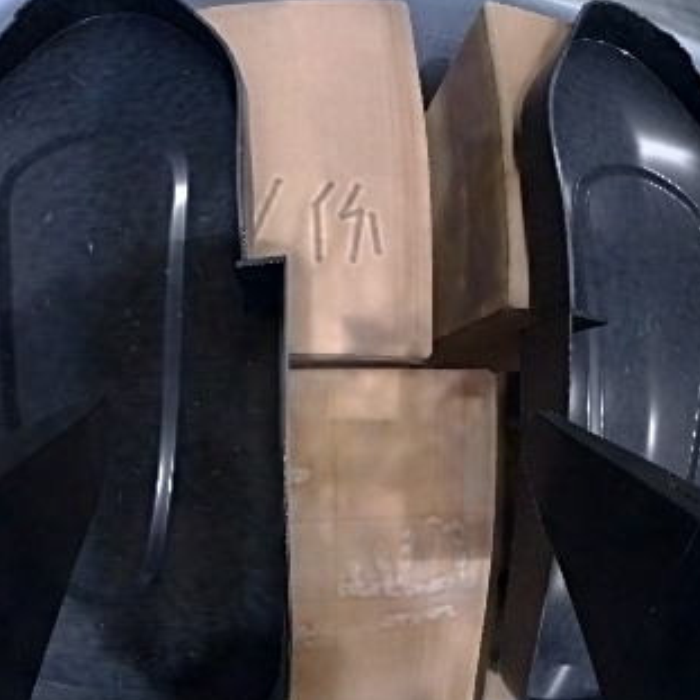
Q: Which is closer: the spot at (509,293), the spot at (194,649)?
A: The spot at (194,649).
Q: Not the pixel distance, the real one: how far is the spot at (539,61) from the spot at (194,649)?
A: 0.287m.
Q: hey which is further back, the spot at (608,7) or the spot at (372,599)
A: The spot at (608,7).
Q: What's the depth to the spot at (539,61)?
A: 0.228m.
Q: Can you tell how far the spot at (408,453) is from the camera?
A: 0.193m.
